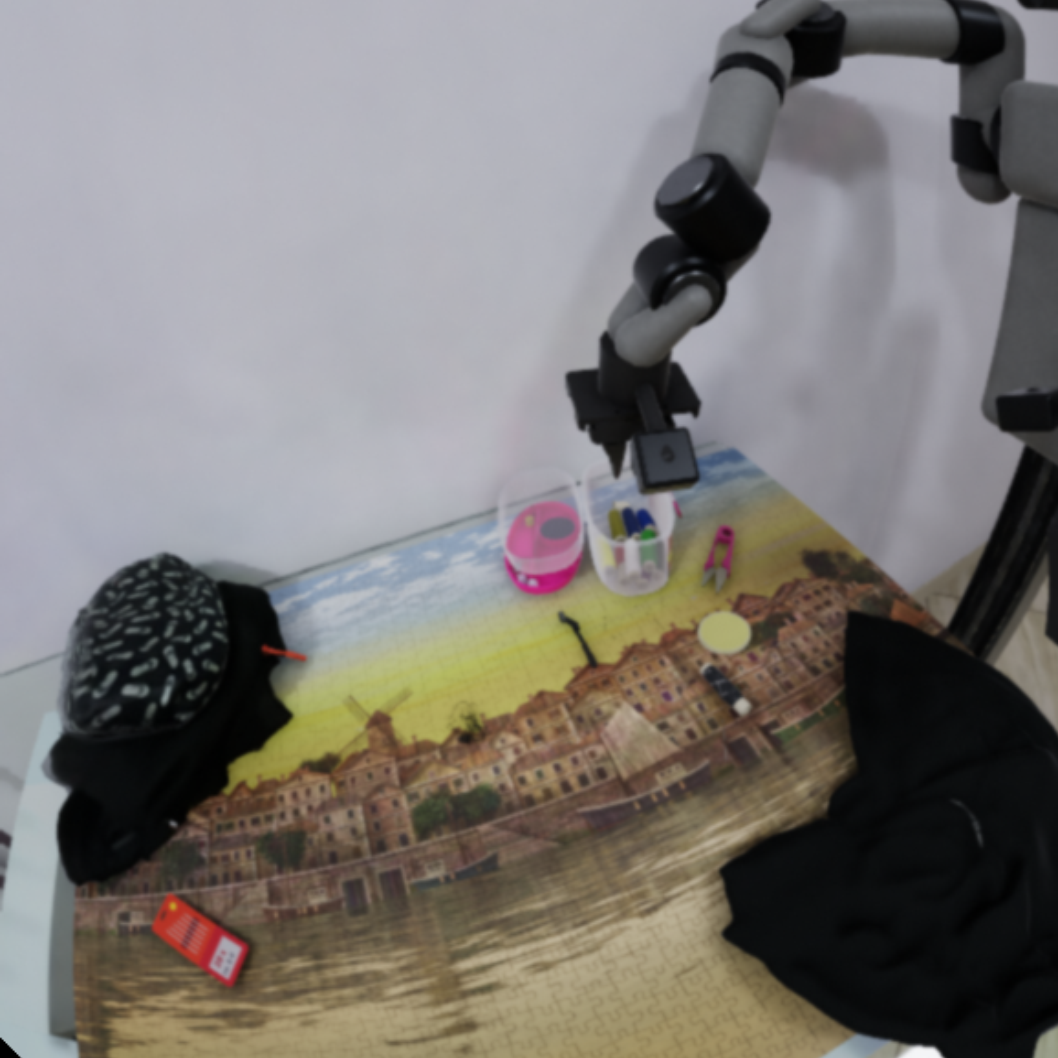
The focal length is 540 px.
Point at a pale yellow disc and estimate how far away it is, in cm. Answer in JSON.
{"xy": [725, 630], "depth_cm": 45.6}
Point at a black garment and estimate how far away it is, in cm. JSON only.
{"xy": [103, 804], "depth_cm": 27.9}
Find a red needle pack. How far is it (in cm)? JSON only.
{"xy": [193, 934], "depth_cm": 23.5}
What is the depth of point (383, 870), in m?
0.30
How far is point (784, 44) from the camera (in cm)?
32.7
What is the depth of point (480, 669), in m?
0.45
